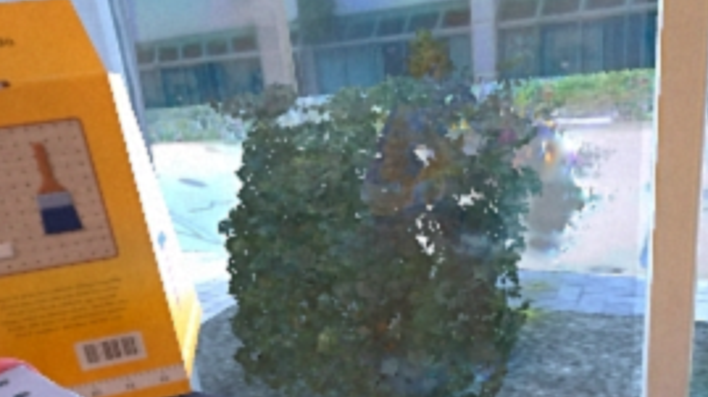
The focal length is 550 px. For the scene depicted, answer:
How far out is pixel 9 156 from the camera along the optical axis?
48.1 cm

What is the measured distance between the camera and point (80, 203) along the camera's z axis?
0.495 m

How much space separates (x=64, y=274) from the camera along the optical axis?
0.504 meters

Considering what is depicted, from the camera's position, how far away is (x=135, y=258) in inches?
20.10

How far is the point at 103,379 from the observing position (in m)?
0.527

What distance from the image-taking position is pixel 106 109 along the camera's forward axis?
0.483 meters

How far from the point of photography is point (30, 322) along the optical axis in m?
0.507

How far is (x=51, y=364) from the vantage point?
517mm
